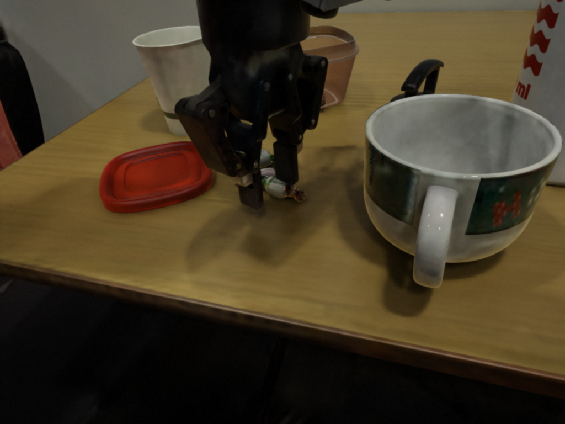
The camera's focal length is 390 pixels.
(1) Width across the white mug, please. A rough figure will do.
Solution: 13 cm.
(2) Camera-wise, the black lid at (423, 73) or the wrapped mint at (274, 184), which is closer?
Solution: The wrapped mint.
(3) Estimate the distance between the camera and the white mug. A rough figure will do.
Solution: 33 cm.
